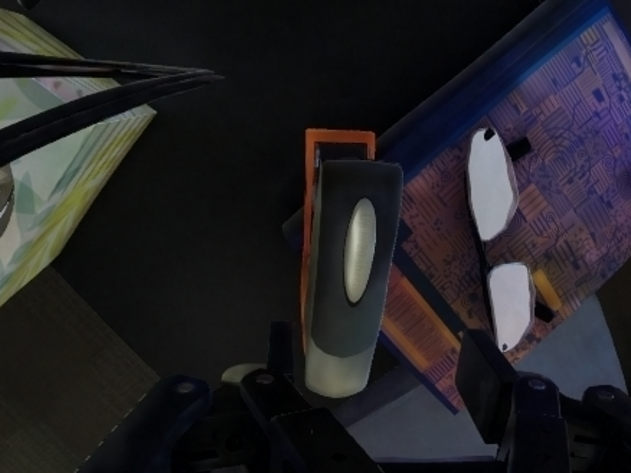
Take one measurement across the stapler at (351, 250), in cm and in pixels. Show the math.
Physical span ≈ 12.9 cm
Edges: (347, 396), (355, 131)
Span in pixels = sqrt((355 - 347)^2 + (396 - 131)^2) = 265 px
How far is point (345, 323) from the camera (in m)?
0.218
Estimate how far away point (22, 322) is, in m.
1.104
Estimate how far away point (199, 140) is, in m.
0.302
